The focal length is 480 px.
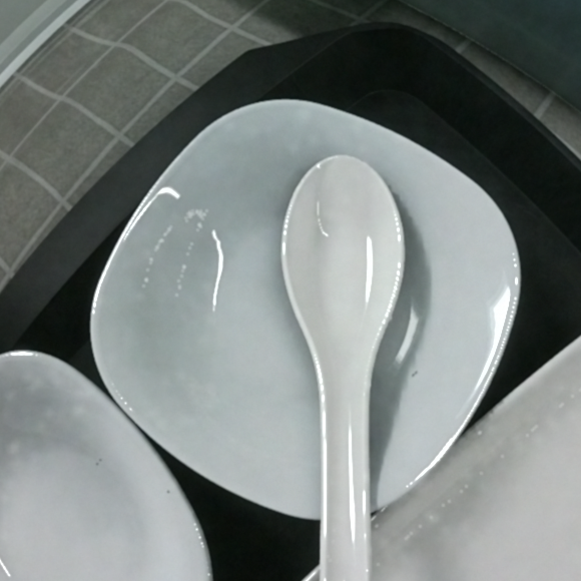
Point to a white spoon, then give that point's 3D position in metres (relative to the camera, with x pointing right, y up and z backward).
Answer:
(341,243), at (0.018, 0.016, -0.168)

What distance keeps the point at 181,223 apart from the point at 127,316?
37 millimetres

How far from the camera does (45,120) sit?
8.22 inches

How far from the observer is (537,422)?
14.1 cm

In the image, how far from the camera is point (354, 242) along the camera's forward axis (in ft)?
0.549

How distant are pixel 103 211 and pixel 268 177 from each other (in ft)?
0.206

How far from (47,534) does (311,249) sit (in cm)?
15.1

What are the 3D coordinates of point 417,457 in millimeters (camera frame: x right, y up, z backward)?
(36, -48, -129)

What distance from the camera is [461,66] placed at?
163mm

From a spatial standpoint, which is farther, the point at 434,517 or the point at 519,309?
the point at 519,309

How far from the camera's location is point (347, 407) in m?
0.141

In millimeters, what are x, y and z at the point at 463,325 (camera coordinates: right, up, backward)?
(55, -10, -146)

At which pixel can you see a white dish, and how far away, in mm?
[52,564], 154 mm

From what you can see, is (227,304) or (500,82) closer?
(227,304)

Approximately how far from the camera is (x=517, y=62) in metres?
0.188

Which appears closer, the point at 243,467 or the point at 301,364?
the point at 243,467

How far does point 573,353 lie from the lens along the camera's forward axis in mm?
133

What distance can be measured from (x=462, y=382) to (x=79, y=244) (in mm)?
143

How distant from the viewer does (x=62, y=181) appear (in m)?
0.203
